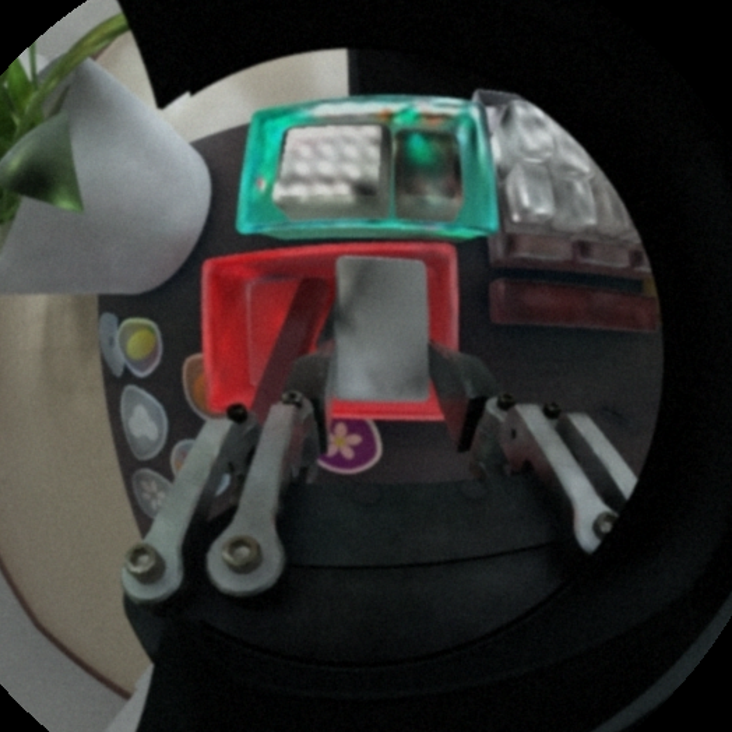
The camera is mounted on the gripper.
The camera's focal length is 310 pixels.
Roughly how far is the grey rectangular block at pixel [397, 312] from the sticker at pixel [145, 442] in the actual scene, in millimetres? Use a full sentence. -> The distance of the grey rectangular block at pixel [397, 312] from the sticker at pixel [145, 442] is about 266 mm.
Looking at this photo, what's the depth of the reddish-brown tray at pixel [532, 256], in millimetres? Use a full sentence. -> From the viewpoint of this photo, the reddish-brown tray at pixel [532, 256] is 162 mm away.
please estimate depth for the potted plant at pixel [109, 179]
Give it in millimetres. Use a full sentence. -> The potted plant at pixel [109, 179] sits 103 mm from the camera.
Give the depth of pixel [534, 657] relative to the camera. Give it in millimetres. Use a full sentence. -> From the viewpoint of this photo, pixel [534, 657] is 11 mm away.
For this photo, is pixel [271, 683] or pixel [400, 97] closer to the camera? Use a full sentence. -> Between pixel [271, 683] and pixel [400, 97], the lens is nearest to pixel [271, 683].
